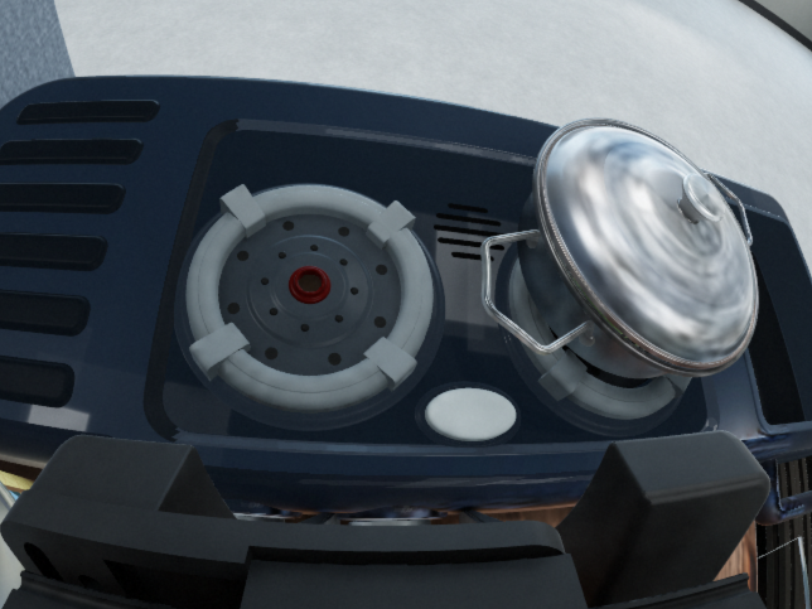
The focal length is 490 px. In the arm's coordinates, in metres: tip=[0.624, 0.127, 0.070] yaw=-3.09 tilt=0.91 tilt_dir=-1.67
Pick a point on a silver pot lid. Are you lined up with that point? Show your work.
Silver pot lid: at (672, 231)
Going straight down, the gripper lands at: (391, 520)
Error right in the image: about 0.064 m
Error up in the image: about 0.071 m
Image right, in the arm's axes = (cos(yaw), sin(yaw)) = (cos(-3.09), sin(-3.09)) = (-0.999, -0.052)
Image up, in the arm's axes = (-sin(yaw), cos(yaw)) = (0.052, -0.999)
Move = error right * image right + error up * image up = 0.064 * (-0.999, -0.052) + 0.071 * (0.052, -0.999) = (-0.060, -0.074) m
Target = tip + move = (0.624, 0.127) + (-0.060, -0.074) = (0.564, 0.053) m
Distance to move = sqrt((-0.060)^2 + (-0.074)^2) = 0.095 m
Lined up (within 0.02 m)? 0.095 >= 0.02, so no
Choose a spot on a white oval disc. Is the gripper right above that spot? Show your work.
White oval disc: at (454, 420)
Going straight down, the gripper lands at: (391, 520)
Error right in the image: about 0.010 m
Error up in the image: about 0.028 m
Image right, in the arm's axes = (cos(yaw), sin(yaw)) = (cos(-3.09), sin(-3.09)) = (-0.999, -0.052)
Image up, in the arm's axes = (-sin(yaw), cos(yaw)) = (0.052, -0.999)
Move = error right * image right + error up * image up = 0.010 * (-0.999, -0.052) + 0.028 * (0.052, -0.999) = (-0.009, -0.028) m
Target = tip + move = (0.624, 0.127) + (-0.009, -0.028) = (0.615, 0.099) m
Distance to move = sqrt((-0.009)^2 + (-0.028)^2) = 0.029 m
Lined up (within 0.02 m)? 0.029 >= 0.02, so no
